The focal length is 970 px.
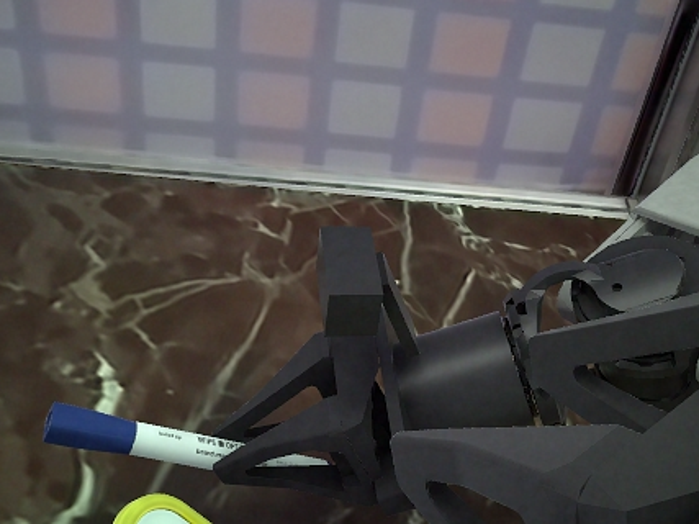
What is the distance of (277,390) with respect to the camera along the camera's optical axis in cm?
46.9

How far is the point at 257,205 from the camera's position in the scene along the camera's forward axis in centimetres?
73.8

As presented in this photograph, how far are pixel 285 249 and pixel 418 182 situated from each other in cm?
16.1

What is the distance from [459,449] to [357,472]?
259mm

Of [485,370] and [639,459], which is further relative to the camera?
[485,370]

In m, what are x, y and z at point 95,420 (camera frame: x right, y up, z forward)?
(-0.118, -0.073, 0.455)

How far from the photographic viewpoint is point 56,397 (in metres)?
0.58

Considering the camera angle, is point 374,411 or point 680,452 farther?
point 374,411

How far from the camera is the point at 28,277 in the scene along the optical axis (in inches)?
25.81

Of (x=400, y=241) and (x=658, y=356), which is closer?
(x=658, y=356)

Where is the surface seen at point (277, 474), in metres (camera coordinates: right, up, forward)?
(-0.035, -0.104, 0.477)

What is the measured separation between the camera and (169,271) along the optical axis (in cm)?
67.4

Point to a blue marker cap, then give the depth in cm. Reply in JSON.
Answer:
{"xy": [89, 428], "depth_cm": 45.1}

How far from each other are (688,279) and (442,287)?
0.28 meters

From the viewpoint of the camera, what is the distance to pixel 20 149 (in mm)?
790

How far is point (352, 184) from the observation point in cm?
80.1

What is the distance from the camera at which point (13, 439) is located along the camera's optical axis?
558mm

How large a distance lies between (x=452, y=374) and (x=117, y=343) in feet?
0.87
